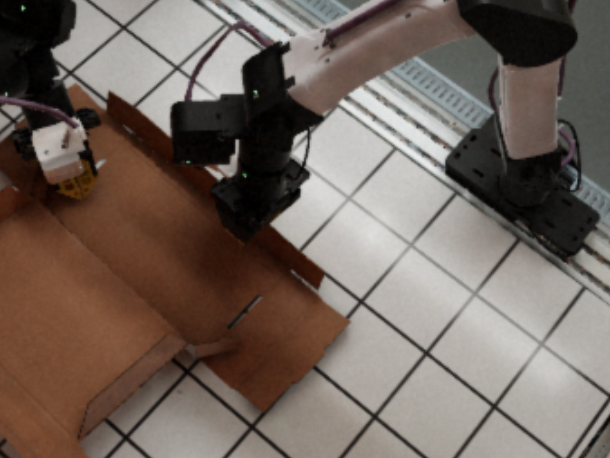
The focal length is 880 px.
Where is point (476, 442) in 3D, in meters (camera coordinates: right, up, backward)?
(0.197, -0.245, -0.994)

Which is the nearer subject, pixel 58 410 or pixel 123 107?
pixel 58 410

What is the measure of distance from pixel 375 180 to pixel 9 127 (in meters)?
0.477

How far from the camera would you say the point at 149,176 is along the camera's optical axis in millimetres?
1123

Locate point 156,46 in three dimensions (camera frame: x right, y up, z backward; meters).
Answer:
(-0.202, 0.249, -1.210)

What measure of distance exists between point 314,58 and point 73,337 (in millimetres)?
415

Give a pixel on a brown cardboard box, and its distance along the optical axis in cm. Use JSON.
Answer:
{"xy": [102, 270], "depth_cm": 101.1}

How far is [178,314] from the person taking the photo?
41.16 inches

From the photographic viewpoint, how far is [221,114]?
877 millimetres

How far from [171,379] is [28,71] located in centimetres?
38.4

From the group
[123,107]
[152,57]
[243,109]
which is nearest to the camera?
[243,109]

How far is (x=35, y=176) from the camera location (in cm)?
111.3

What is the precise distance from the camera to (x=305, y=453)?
3.223ft

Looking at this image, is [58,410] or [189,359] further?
[189,359]

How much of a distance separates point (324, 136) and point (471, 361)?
0.350m

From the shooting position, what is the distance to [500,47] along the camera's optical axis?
0.753m

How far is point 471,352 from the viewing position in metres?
1.040

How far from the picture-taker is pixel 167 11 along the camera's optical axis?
1236 millimetres
